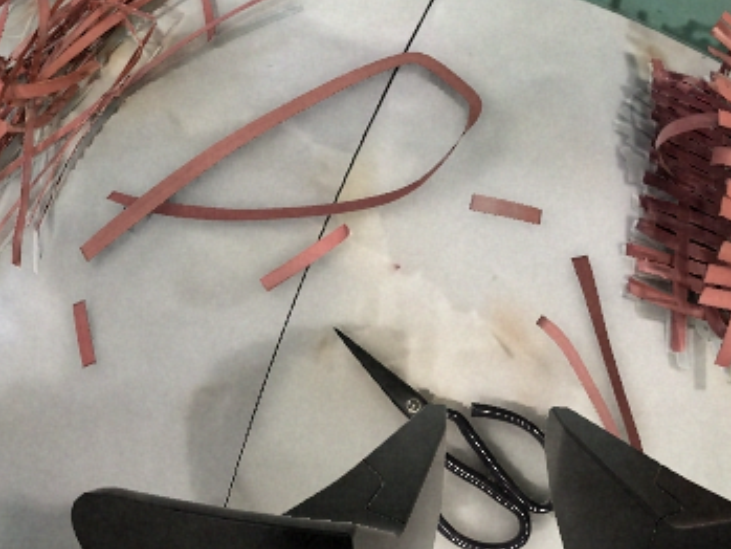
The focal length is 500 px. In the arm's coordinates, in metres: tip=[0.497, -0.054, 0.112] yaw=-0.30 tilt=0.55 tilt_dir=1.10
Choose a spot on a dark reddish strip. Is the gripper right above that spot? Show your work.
Dark reddish strip: at (600, 323)
Spot straight below the gripper: (429, 427)
Error right in the picture ~ 0.103 m
Error up in the picture ~ 0.065 m
Picture right, in the arm's axes = (cos(yaw), sin(yaw)) = (cos(-0.30), sin(-0.30)) = (0.955, -0.296)
Picture up, in the arm's axes = (-sin(yaw), cos(yaw)) = (0.296, 0.955)
Move = error right * picture right + error up * picture up = 0.103 * (0.955, -0.296) + 0.065 * (0.296, 0.955) = (0.118, 0.032) m
New position = tip + move = (0.497, -0.054) + (0.118, 0.032) = (0.615, -0.022) m
Distance to move = sqrt(0.118**2 + 0.032**2) = 0.122 m
Lined up (within 0.02 m)? 0.122 >= 0.02, so no
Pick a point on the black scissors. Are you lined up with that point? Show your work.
Black scissors: at (512, 499)
Spot straight below the gripper: (429, 427)
Error right in the picture ~ 0.048 m
Error up in the picture ~ -0.041 m
Picture right, in the arm's axes = (cos(yaw), sin(yaw)) = (cos(-0.30), sin(-0.30)) = (0.955, -0.296)
Picture up, in the arm's axes = (-sin(yaw), cos(yaw)) = (0.296, 0.955)
Move = error right * picture right + error up * picture up = 0.048 * (0.955, -0.296) + (-0.041) * (0.296, 0.955) = (0.034, -0.053) m
New position = tip + move = (0.497, -0.054) + (0.034, -0.053) = (0.531, -0.107) m
Distance to move = sqrt(0.034**2 + (-0.053)**2) = 0.063 m
Lined up (within 0.02 m)? 0.063 >= 0.02, so no
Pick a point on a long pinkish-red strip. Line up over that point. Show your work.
Long pinkish-red strip: at (97, 244)
Spot straight below the gripper: (429, 427)
Error right in the picture ~ -0.224 m
Error up in the picture ~ 0.097 m
Picture right, in the arm's axes = (cos(yaw), sin(yaw)) = (cos(-0.30), sin(-0.30)) = (0.955, -0.296)
Picture up, in the arm's axes = (-sin(yaw), cos(yaw)) = (0.296, 0.955)
Move = error right * picture right + error up * picture up = -0.224 * (0.955, -0.296) + 0.097 * (0.296, 0.955) = (-0.185, 0.159) m
New position = tip + move = (0.497, -0.054) + (-0.185, 0.159) = (0.312, 0.105) m
Distance to move = sqrt((-0.185)**2 + 0.159**2) = 0.244 m
Lined up to begin with (within 0.02 m)? 0.244 >= 0.02, so no
